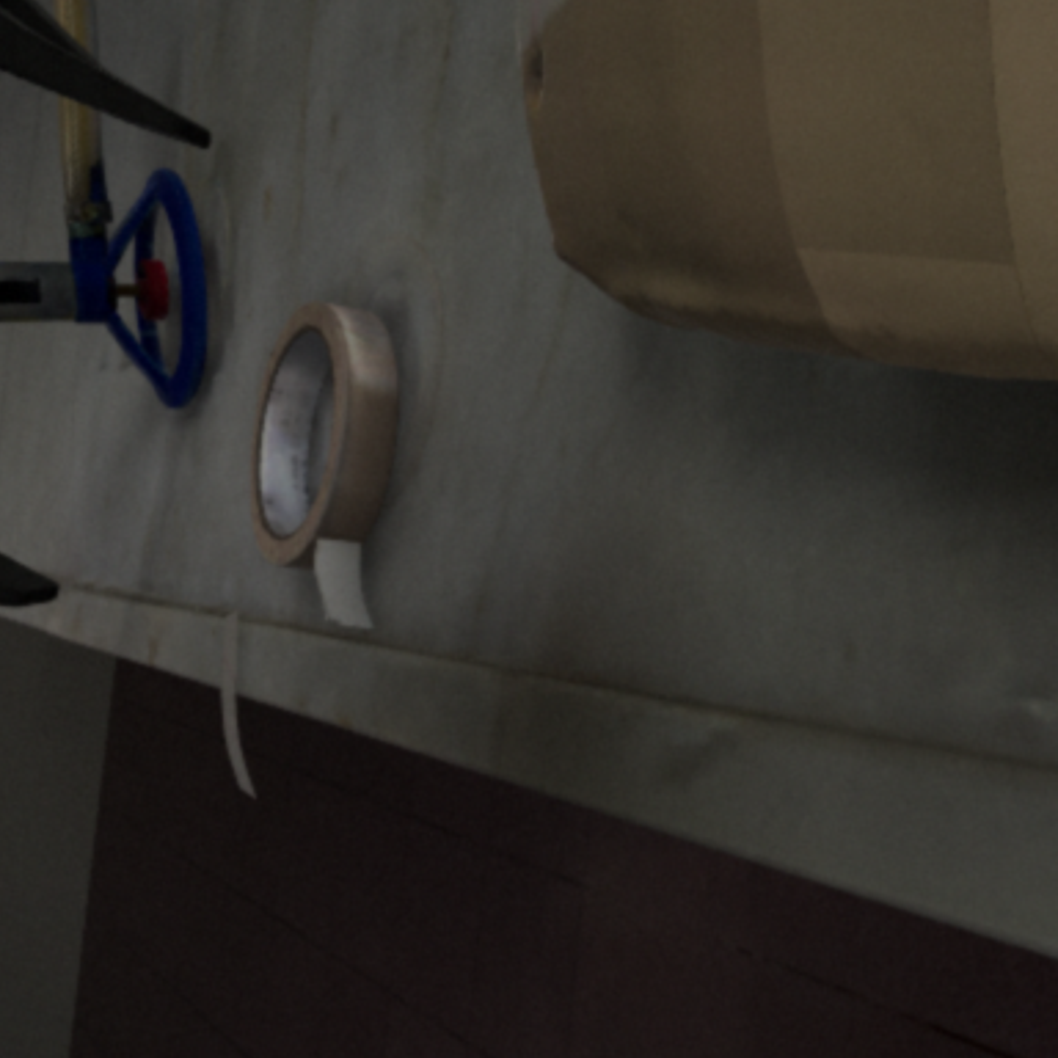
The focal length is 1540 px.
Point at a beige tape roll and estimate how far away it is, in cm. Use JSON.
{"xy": [370, 409], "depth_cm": 52.7}
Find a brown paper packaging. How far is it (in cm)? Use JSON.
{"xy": [759, 20], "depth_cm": 24.0}
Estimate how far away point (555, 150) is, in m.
0.320
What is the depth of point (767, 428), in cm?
35.5
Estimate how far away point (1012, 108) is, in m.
0.208
